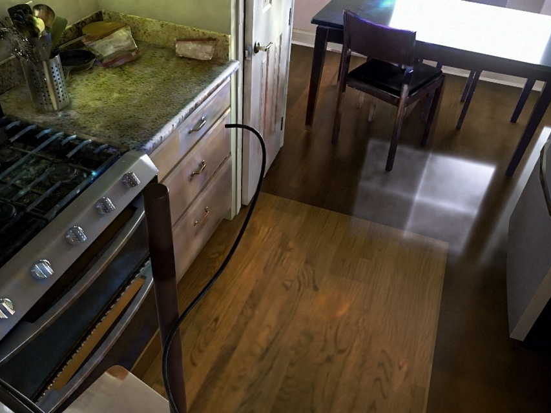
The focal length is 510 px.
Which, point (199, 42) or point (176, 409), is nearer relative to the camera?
point (176, 409)

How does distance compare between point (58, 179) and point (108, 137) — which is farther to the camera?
point (108, 137)

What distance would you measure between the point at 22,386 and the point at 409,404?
1.383m

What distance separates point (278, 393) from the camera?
1948mm

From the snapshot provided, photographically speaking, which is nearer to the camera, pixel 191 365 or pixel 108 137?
pixel 108 137

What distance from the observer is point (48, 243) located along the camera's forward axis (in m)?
1.209

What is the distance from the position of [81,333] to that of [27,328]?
291 mm

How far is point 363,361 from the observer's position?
2.084 m

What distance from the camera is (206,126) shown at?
2.015 metres

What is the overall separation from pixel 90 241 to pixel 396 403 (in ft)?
4.346

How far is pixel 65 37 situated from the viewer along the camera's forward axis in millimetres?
2013

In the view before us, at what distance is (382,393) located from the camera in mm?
1978

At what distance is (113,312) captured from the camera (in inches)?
60.41

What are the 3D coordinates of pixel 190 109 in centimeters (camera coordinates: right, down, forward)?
(-30.4, -34.6, 179.5)

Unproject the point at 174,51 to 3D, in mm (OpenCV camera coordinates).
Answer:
(-429, -657, 2143)

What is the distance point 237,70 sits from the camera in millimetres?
2200

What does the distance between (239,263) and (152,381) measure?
714 mm
